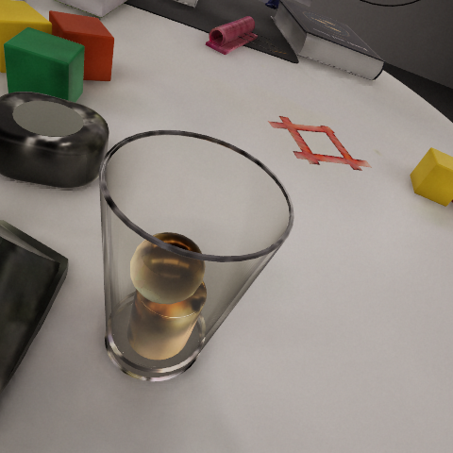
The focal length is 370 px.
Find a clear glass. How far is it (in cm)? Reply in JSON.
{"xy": [164, 281], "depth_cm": 13.0}
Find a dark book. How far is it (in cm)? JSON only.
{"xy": [324, 46], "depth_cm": 76.2}
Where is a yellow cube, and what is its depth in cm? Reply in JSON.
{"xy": [436, 184], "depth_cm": 47.9}
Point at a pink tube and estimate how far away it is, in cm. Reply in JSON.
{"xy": [229, 32], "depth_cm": 62.5}
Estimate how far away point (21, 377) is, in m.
0.182
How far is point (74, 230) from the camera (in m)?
0.256
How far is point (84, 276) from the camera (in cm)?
23.4
